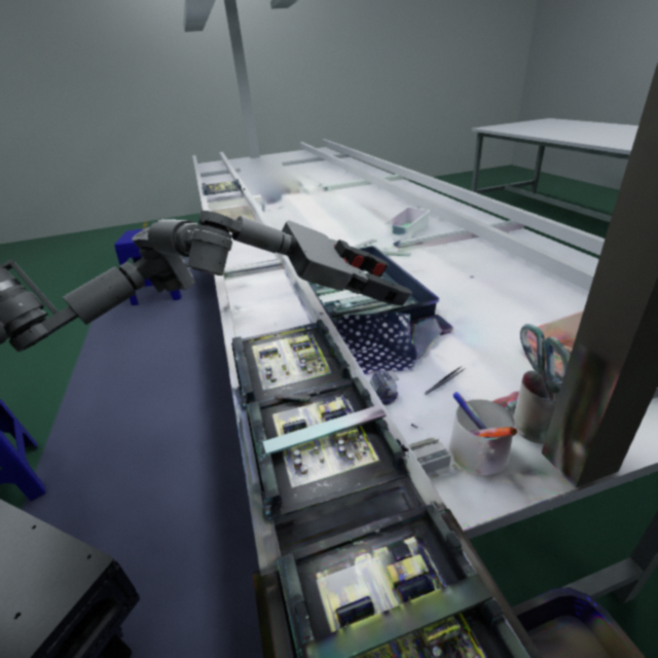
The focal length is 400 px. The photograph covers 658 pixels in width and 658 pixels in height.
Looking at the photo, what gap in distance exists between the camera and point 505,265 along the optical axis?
49.14 inches

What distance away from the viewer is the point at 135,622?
1161mm

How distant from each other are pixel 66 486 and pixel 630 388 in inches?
73.11

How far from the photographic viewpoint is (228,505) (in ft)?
4.79

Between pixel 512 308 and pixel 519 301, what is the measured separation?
47mm

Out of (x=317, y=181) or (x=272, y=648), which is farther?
(x=317, y=181)

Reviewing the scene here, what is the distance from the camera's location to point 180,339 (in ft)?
8.01

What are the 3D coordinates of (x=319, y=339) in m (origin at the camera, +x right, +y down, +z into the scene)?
(-0.021, 0.023, 0.849)

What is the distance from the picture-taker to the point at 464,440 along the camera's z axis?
0.61m

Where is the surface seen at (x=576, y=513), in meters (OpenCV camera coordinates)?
(0.821, 0.613, 1.338)

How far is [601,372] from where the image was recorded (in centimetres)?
50.6

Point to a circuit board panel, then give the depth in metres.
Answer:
(307, 362), 0.783 metres

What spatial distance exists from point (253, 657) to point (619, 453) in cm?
104.9

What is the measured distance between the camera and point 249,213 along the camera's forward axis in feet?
6.36

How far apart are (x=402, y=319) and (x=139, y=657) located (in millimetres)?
1148

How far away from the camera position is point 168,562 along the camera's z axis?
4.264ft

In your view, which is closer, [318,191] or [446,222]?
[446,222]

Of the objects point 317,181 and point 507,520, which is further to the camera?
point 317,181
